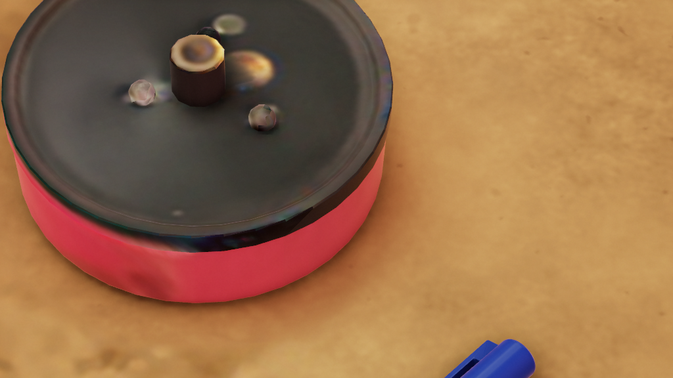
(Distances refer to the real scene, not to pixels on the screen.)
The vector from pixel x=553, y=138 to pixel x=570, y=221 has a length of 2.5 centimetres.
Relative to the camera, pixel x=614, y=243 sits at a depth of 45.8 centimetres.
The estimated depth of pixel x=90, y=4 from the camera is 46.5 centimetres.
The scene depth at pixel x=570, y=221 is 46.2 centimetres.
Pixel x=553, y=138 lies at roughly 47.8 centimetres from the camera.
